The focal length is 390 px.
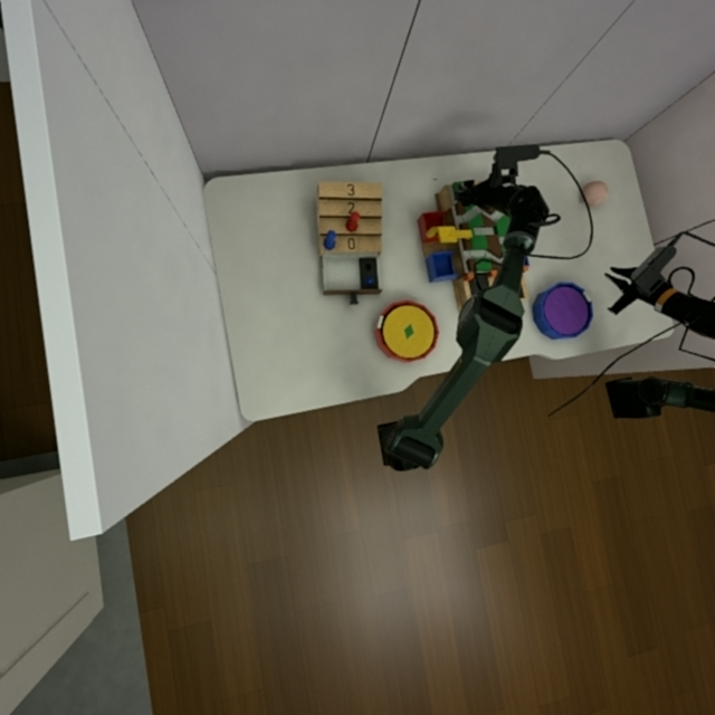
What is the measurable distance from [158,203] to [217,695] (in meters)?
1.81

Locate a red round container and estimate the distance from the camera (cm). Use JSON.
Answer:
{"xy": [379, 339], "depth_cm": 91.8}

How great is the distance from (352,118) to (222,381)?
63.7cm

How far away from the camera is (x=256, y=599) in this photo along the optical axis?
5.041ft

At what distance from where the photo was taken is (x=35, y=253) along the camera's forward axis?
243mm

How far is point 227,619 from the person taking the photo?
1.51 metres

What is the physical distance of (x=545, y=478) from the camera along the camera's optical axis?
5.881ft

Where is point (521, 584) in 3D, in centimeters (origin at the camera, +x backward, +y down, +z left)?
(-172.5, 101.4, -73.0)

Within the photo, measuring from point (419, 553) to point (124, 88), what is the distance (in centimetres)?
176.0

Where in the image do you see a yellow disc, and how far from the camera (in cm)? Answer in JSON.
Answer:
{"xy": [410, 339], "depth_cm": 92.9}

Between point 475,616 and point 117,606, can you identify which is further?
point 475,616

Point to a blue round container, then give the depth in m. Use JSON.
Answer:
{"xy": [541, 323], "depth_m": 1.008}

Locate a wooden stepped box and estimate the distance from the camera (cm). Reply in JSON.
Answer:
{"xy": [361, 263], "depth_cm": 94.5}

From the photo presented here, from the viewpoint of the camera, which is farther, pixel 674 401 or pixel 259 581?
pixel 259 581

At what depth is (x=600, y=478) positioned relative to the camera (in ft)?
6.04

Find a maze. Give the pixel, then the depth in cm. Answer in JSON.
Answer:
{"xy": [457, 260], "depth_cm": 100.7}

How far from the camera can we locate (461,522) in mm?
1706

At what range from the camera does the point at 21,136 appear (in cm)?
24.8

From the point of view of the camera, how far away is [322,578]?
158.6 centimetres

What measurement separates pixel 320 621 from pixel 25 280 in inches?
70.28

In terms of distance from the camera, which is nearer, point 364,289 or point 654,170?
point 364,289

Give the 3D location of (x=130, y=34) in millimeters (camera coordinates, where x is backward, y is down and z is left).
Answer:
(-500, -418, 294)
